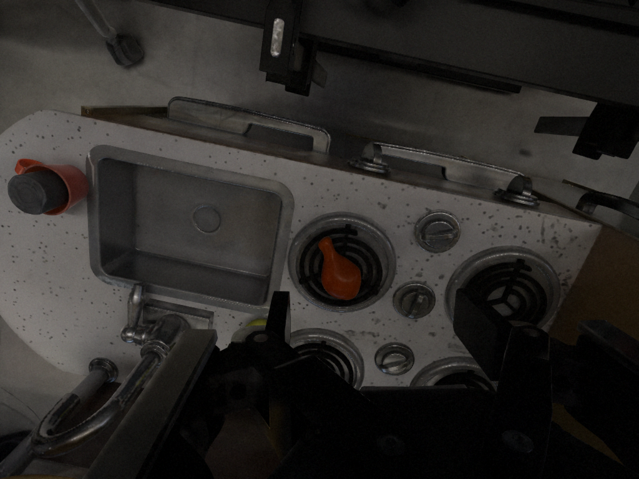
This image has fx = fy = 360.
<question>What's the spatial distance between the chair seen at [131, 53] and the spot at [244, 463]?
(a) 160.0 in
(b) 35.3 in
(c) 16.6 in
(d) 75.2 in</question>
<answer>b</answer>
<question>How far is the sink seen at [143, 196] located from the faucet seen at [42, 442]?
(a) 12.1 in
(b) 8.6 in</question>
<answer>a</answer>
<question>What's the depth of the hob knob seen at [414, 304] in this frame?
(a) 8.3 in
(b) 17.6 in</question>
<answer>b</answer>
<question>Checking: how far is the metal fixture seen at [372, 156] from my camera right now?
(a) 17.3 in
(b) 8.8 in</question>
<answer>a</answer>
<question>How far does the sink seen at [143, 196] lie from the point of view of this shot?
(a) 20.2 in
(b) 31.0 in</question>
<answer>a</answer>
